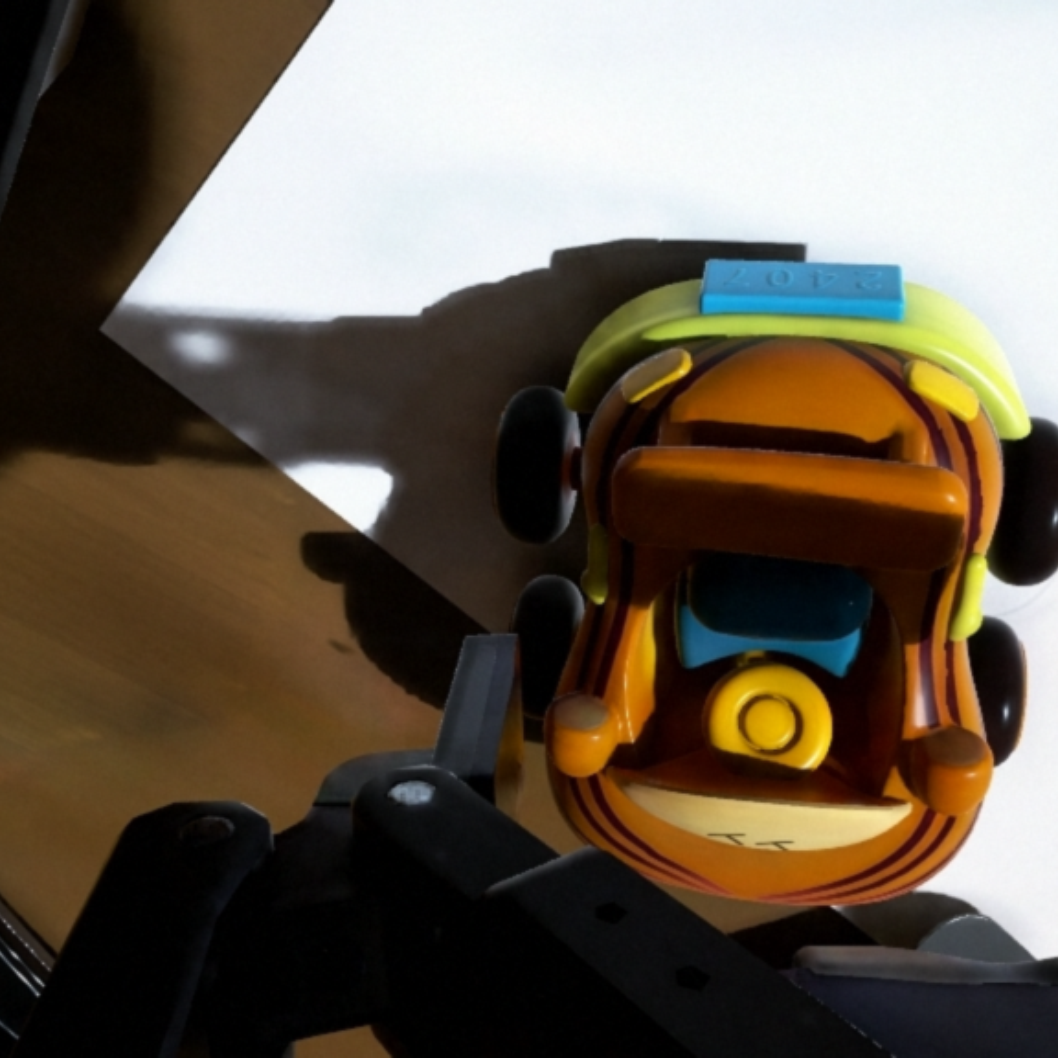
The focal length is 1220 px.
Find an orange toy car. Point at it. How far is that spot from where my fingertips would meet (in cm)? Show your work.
Where the fingertips would meet: pixel (822, 663), depth ≈ 17.1 cm
Orange toy car: pixel (877, 461), depth ≈ 16.4 cm
Ahead = object depth − fingertip depth = 16.4 − 17.1 = -0.7 cm
Right of the fingertips ≈ 0.6 cm
Down from the fingertips ≈ -2.8 cm
Distance = √(ahead² + right² + down²) = √((-0.7)² + 0.6² + (-2.8)²) = 2.9 cm
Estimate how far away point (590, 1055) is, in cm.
9.9
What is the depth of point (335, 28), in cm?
20.4
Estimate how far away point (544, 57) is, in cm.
20.0
